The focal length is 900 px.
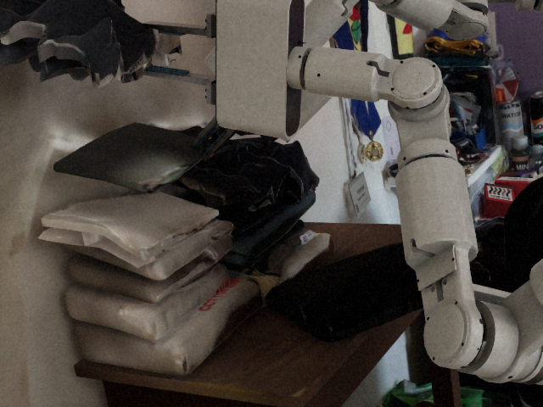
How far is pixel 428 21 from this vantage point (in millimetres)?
1279

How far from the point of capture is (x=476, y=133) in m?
2.290

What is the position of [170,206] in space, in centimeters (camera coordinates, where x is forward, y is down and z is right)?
(130.1, 0.4, -14.6)

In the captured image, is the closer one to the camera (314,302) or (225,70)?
(225,70)

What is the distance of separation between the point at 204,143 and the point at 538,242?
0.815 m

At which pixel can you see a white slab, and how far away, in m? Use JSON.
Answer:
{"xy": [472, 179], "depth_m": 2.130}

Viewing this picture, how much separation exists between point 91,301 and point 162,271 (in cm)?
12.4

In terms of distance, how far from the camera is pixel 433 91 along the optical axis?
3.038 ft

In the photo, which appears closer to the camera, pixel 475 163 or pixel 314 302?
pixel 314 302

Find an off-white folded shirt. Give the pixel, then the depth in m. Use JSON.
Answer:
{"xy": [137, 218], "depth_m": 1.232}

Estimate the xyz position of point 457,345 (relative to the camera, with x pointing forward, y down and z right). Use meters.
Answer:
(0.817, 0.129, 0.169)

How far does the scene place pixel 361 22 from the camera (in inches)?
80.18

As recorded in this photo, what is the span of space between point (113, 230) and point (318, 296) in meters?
0.336

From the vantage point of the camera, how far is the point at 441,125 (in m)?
0.947

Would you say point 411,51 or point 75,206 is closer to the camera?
point 75,206

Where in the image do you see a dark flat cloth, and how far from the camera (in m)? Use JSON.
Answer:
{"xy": [148, 158], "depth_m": 1.207}

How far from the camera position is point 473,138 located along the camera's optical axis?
2.270 meters

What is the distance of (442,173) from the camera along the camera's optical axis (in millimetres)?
890

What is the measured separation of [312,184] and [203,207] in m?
0.284

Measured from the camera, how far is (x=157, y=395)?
1.272m
